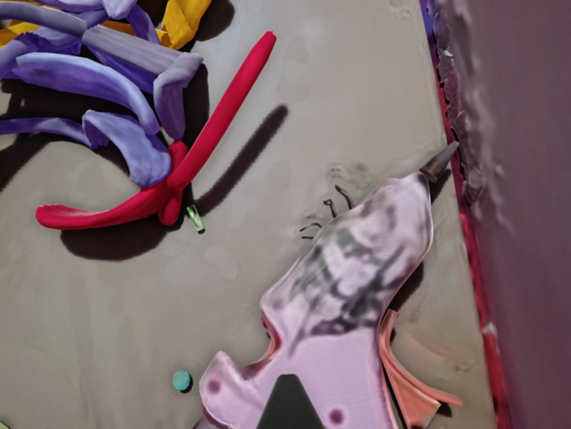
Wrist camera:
Can you estimate how far the purple petal seen at (167, 83) is from the pink glue gun seen at (387, 246)? [centimeters] Just the number.
9.3
Guess how far the small teal pom pom seen at (178, 382) is from the lens. [centimeters] Just the number.
15.0
What depth does the camera see the spot at pixel (91, 135) at? [centimeters] Just the number.
15.9
I'd like to know which is nearer the camera: the spot at pixel (220, 410) or the spot at pixel (38, 324).
spot at pixel (220, 410)
please estimate depth for the purple petal seen at (167, 83)
[centimeters] Just the number.
14.3
How distant is the spot at pixel (91, 135) from the small teal pom pom seen at (178, 382)? [centimeters] Just the number.
9.8
